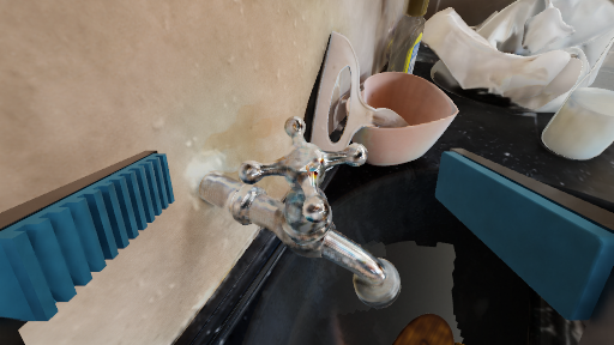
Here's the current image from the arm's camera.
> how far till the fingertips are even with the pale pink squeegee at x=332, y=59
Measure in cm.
Around 19.3 cm to go.
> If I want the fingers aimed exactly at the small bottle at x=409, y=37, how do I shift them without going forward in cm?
13.7 cm to the right and 7.8 cm up in the tool frame.
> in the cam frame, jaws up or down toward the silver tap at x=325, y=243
Looks like down.
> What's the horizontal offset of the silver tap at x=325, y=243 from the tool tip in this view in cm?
1.1 cm to the right, more or less.
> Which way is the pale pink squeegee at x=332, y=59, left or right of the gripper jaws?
The answer is right.
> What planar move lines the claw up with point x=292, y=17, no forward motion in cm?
The move is 1.0 cm to the left and 7.1 cm up.
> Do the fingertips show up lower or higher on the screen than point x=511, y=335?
In the camera image, the fingertips appear higher than point x=511, y=335.
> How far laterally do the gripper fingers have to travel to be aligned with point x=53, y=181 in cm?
Maybe 9.6 cm to the left.
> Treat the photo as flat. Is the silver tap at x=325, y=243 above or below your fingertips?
The silver tap at x=325, y=243 appears below the fingertips in the photo.
